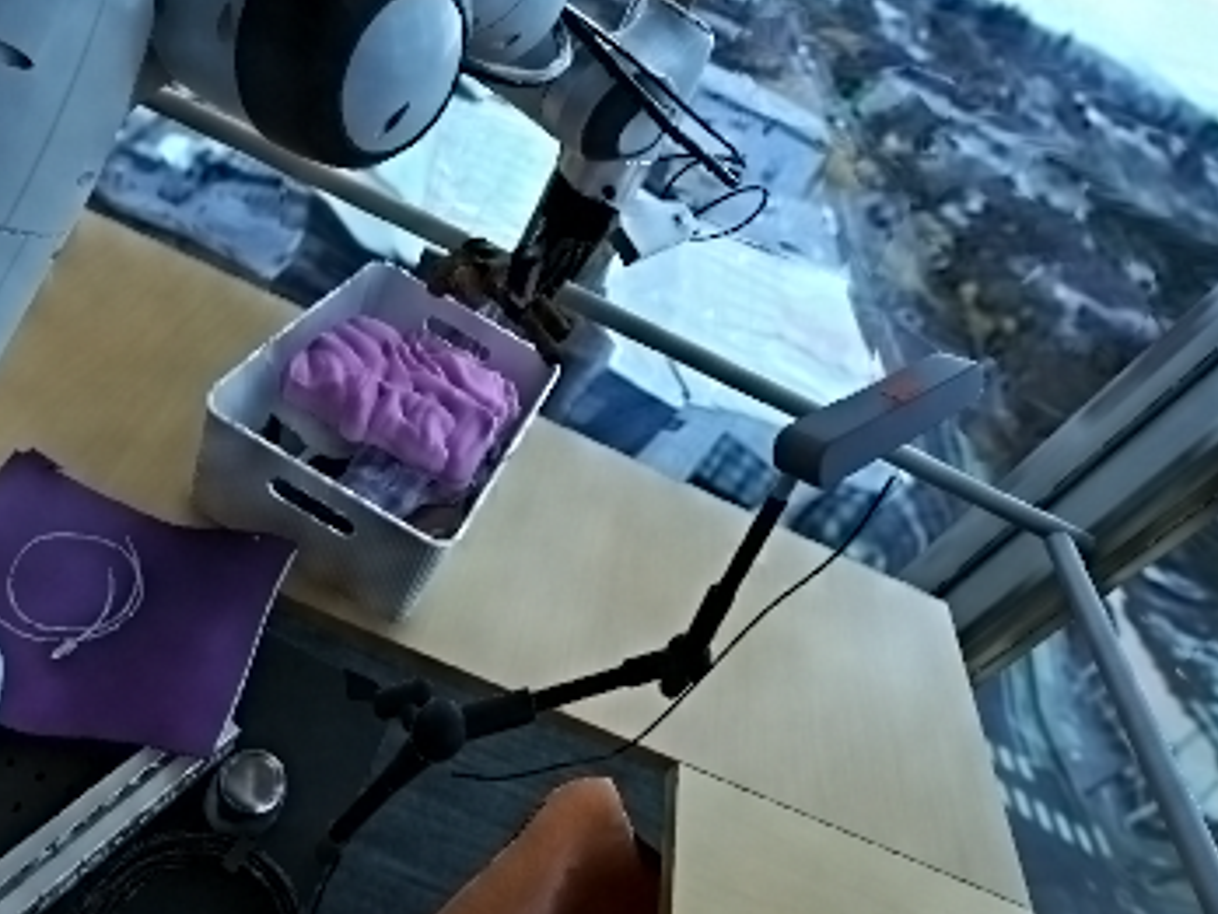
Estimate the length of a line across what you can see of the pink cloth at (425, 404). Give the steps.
True span ≈ 23.8 cm
Opposite edges: (308, 345), (492, 438)
Span in pixels = √((492 − 308)² + (438 − 345)²) = 206 px
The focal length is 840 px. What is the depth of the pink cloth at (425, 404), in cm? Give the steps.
Depth = focal length × true span / span in pixels = 840 × 23.8 / 206 = 97.0 cm
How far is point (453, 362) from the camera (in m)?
1.029
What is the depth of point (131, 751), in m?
0.692
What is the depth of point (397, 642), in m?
0.893
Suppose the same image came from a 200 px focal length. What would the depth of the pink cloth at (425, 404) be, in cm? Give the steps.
Depth = focal length × true span / span in pixels = 200 × 23.8 / 206 = 23.1 cm
